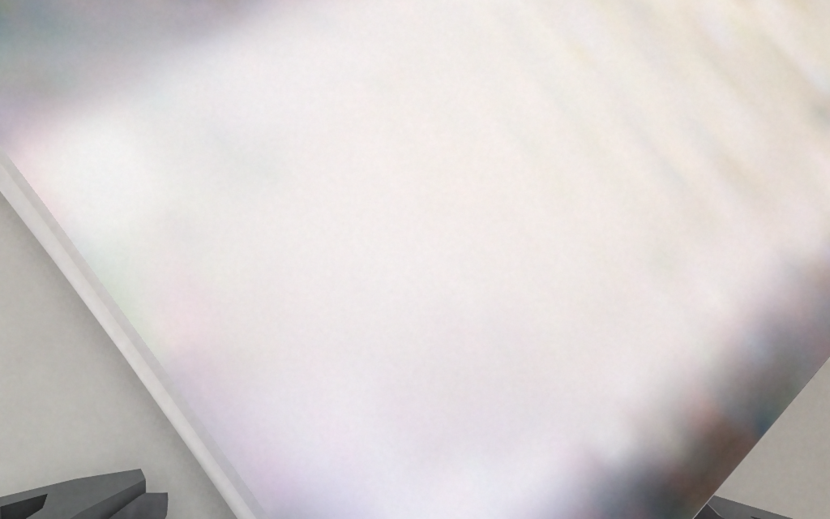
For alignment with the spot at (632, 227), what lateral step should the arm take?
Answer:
My estimate is 3.1 cm to the right.
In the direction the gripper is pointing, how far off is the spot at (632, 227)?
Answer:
0.6 cm from the fingertips.
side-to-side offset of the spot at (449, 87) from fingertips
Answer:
Maybe 0.4 cm to the right.
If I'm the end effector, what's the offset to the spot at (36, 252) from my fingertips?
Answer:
Travel 8.0 cm to the left, 3.0 cm up and 4.9 cm forward.
